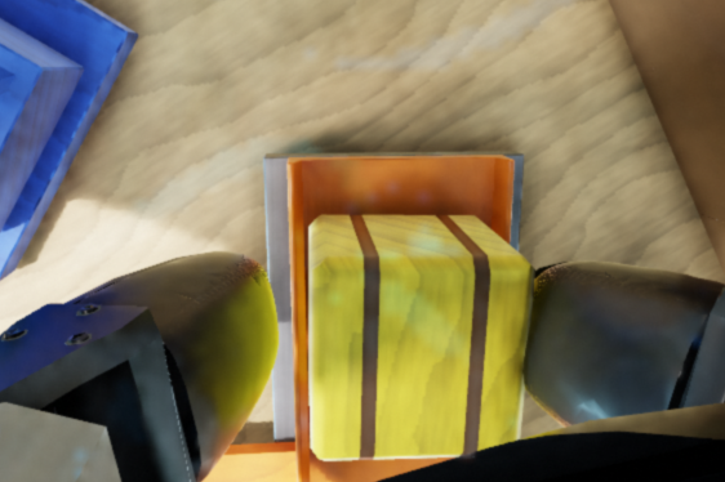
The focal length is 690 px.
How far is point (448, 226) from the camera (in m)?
0.10
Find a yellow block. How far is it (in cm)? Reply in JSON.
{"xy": [403, 338], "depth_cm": 8.8}
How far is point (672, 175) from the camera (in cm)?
12.6
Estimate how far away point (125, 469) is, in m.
0.07
